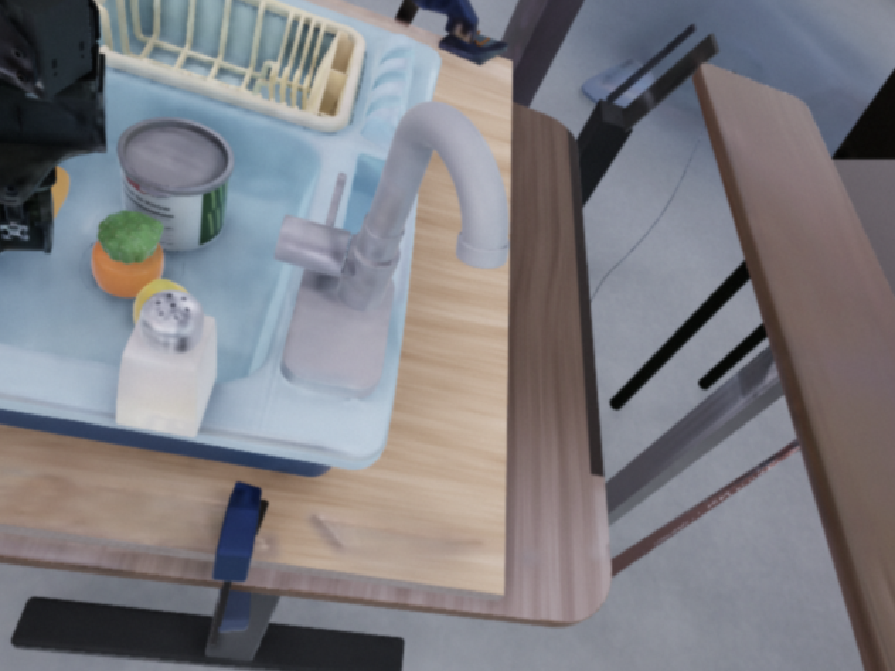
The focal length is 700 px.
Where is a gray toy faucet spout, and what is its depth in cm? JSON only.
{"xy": [419, 145], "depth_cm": 30.9}
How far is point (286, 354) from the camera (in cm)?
36.4
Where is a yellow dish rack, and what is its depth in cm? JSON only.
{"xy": [334, 89], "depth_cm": 54.0}
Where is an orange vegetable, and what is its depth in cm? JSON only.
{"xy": [121, 242], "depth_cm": 39.2}
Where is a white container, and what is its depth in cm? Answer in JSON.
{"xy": [156, 364], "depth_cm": 28.8}
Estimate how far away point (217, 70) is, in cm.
55.9
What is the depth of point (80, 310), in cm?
40.6
